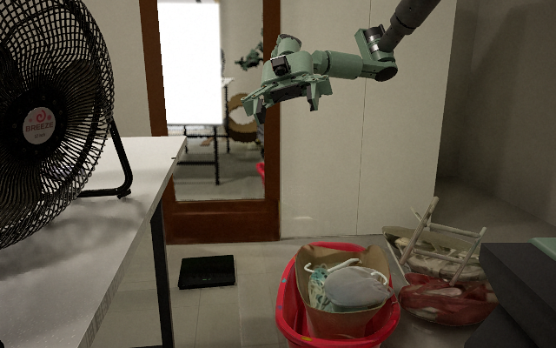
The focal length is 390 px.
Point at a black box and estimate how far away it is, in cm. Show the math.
Position in the image: (222, 272)
Edge pixels: (179, 274), (234, 270)
Size in the image = √((234 - 179)² + (274 - 270)²) = 55 px
Actual size ≈ 26.2 cm
Depth = focal length × actual size / size in the image = 390 × 26.2 / 55 = 185.8 cm
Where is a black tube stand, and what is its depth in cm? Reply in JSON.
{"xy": [122, 157], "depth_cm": 58.3}
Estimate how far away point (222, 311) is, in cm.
165.0
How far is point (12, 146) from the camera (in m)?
0.370
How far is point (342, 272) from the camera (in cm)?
147.7
